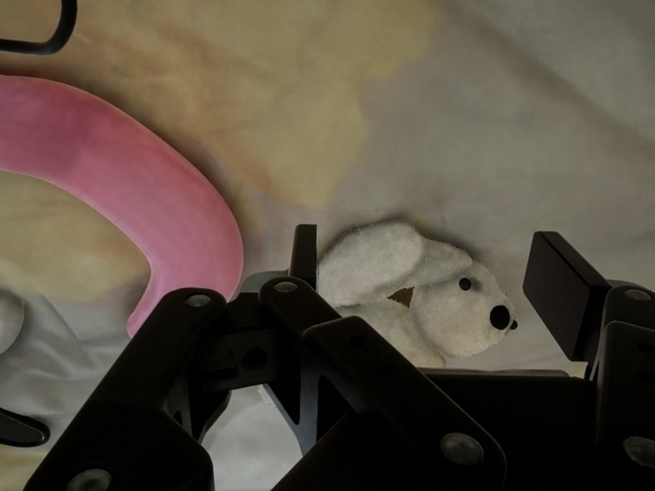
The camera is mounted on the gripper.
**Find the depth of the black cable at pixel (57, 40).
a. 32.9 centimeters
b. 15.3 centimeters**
b

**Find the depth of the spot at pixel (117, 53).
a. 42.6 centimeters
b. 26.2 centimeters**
b

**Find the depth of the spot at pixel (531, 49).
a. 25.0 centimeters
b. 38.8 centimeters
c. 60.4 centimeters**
a

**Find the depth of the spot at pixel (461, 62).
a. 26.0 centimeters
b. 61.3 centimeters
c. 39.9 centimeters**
a

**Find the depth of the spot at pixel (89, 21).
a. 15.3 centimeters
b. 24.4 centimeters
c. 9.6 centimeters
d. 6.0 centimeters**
b

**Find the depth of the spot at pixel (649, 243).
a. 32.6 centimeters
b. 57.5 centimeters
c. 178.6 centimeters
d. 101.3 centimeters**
a

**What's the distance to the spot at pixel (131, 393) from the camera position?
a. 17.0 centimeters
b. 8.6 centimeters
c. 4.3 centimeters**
b

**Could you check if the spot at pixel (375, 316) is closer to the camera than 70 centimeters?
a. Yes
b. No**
a

